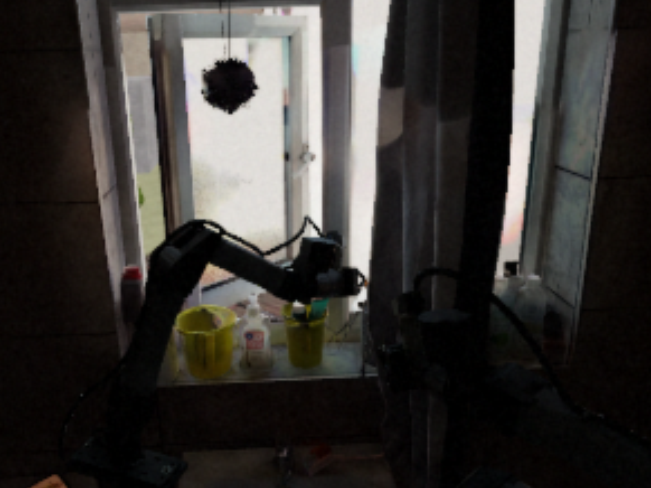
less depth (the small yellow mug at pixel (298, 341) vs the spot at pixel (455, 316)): The spot at pixel (455, 316)
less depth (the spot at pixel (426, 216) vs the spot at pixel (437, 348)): The spot at pixel (437, 348)
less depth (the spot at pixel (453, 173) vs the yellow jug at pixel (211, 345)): The spot at pixel (453, 173)
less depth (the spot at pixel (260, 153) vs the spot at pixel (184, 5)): The spot at pixel (184, 5)
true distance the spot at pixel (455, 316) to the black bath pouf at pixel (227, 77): 26.9 inches
